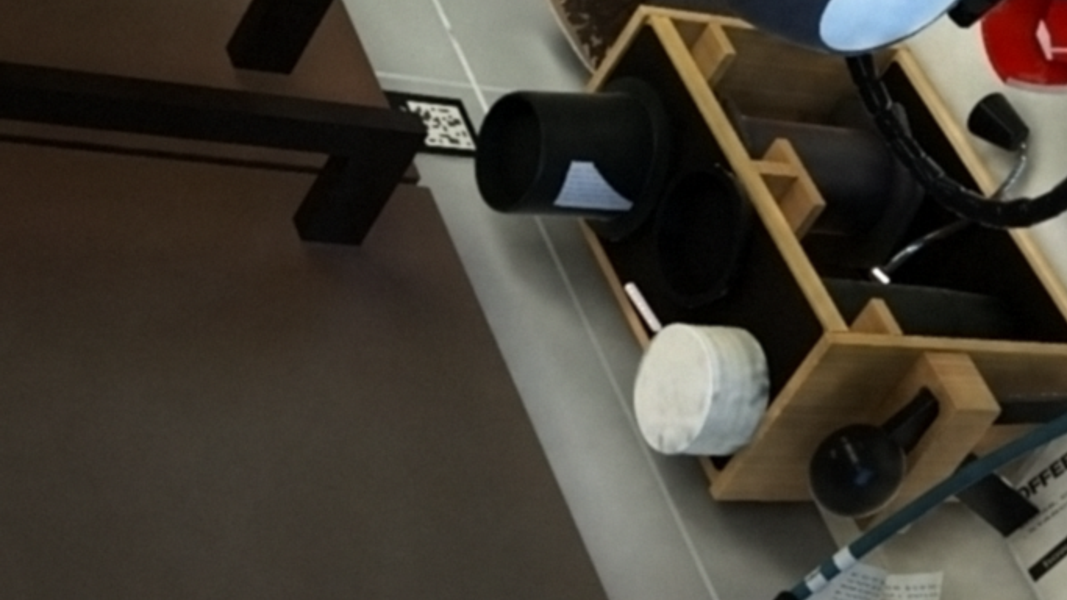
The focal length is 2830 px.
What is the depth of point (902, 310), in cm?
152.2
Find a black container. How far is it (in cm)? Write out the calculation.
Position in the image: (533, 149)
Edges: (474, 157), (674, 157)
Span in pixels = 674 - 474 = 200 px
Physical span ≈ 11.1 cm
Distance = focal length * physical span / span in pixels = 2830 * 11.1 / 200 = 157.1 cm
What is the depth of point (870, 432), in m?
1.425
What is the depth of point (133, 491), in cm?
80.2
